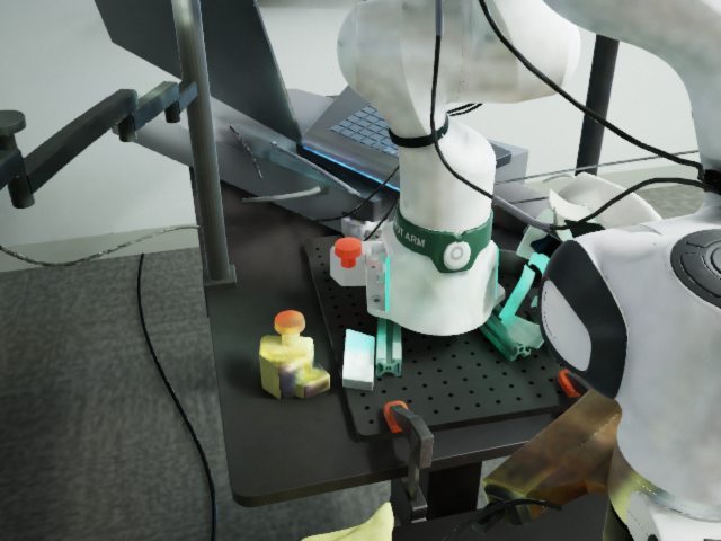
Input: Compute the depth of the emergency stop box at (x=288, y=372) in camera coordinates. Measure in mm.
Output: 863
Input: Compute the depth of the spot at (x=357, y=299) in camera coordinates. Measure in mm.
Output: 1043
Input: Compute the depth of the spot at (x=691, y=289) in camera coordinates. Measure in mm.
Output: 356
